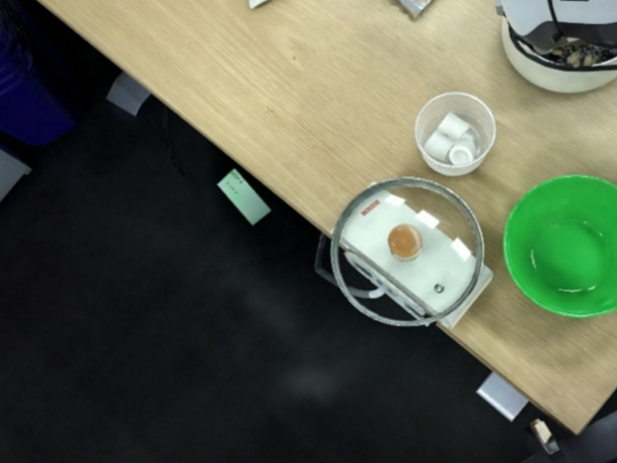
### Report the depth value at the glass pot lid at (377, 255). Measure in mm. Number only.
915

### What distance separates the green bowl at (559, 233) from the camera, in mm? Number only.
972

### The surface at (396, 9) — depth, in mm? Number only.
1070

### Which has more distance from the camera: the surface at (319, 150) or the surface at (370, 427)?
surface at (370, 427)

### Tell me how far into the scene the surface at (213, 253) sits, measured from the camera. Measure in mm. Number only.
1806

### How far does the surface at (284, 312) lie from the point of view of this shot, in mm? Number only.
1754

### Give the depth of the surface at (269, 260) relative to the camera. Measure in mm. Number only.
1785

